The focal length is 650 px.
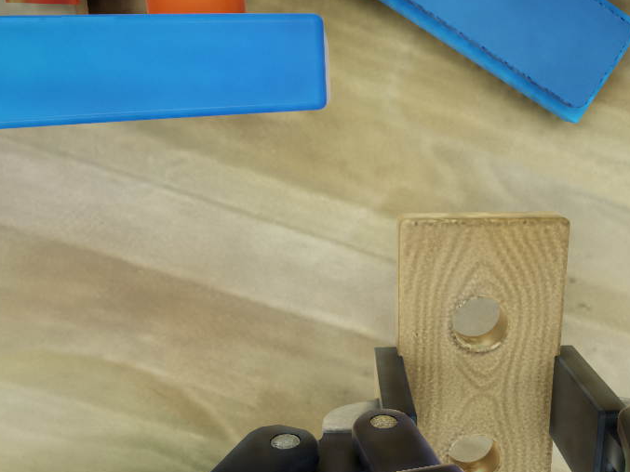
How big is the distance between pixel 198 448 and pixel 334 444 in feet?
0.39

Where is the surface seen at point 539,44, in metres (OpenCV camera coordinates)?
(0.062, -0.053, 0.180)

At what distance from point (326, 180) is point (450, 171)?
3.9cm

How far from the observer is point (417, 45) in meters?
0.20

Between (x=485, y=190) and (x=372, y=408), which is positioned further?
(x=485, y=190)

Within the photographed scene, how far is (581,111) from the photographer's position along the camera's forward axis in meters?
0.19

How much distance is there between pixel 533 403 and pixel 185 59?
0.377 ft

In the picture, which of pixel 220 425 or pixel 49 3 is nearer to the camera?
pixel 49 3

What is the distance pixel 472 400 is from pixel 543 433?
0.02 metres

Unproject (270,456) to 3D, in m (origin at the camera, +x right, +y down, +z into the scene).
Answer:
(-0.008, 0.038, 0.111)

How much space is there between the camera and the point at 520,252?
0.15 m

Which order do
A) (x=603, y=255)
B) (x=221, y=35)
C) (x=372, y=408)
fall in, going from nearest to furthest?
(x=221, y=35) < (x=372, y=408) < (x=603, y=255)

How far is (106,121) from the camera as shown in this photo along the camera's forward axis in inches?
4.10

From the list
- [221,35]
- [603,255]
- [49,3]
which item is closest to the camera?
[221,35]

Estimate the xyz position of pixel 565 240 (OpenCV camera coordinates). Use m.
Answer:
(0.058, 0.001, 0.149)

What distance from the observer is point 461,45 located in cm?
18.6

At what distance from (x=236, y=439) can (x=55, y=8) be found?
5.72 inches

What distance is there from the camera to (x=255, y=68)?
109 millimetres

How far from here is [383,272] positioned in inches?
8.33

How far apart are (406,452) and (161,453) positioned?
14.3 cm

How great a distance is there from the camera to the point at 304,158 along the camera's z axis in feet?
0.67

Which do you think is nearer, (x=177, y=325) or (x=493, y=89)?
(x=493, y=89)

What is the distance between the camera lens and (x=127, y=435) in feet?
0.75
